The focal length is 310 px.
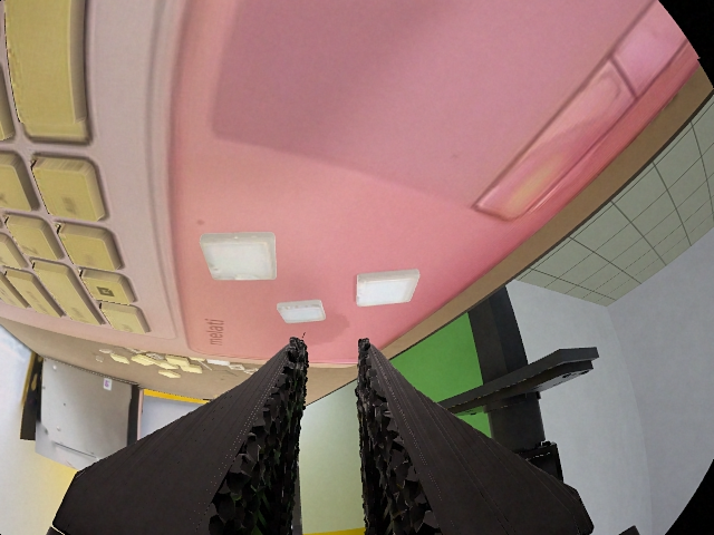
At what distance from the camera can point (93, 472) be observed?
2.2cm

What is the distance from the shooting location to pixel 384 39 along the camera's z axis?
3.0 cm

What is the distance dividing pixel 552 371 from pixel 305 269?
261 mm

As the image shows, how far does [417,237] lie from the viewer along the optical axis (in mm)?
66

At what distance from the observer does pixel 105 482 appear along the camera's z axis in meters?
0.021

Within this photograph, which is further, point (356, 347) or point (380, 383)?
point (356, 347)

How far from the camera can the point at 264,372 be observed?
0.208 feet

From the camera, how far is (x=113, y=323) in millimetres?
83

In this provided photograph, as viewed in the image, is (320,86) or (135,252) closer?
(320,86)

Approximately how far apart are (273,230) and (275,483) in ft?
0.205

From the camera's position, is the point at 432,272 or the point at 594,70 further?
the point at 432,272

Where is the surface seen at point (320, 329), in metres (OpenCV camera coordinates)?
(-0.012, 0.021, 0.104)

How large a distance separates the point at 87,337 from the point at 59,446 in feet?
1.005

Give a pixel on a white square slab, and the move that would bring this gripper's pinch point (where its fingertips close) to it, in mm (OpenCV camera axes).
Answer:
(317, 311), offset (-3, -16, -10)

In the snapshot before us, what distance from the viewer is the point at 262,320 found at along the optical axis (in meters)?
0.093

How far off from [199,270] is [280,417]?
3.9 cm

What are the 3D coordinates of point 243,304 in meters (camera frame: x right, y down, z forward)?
(-0.032, 0.011, 0.083)

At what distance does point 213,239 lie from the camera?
0.055 meters
